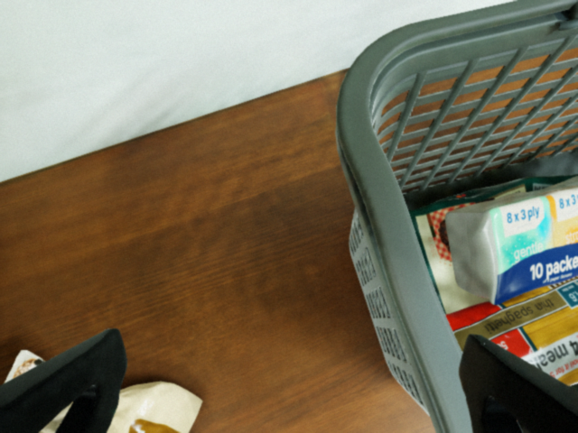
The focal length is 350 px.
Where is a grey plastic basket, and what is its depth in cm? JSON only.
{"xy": [413, 324], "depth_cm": 15.6}
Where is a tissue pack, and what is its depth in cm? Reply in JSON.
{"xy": [483, 247], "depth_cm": 25.9}
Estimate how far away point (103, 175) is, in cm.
48.4
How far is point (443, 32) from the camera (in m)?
0.209
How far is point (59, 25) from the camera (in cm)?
32.1
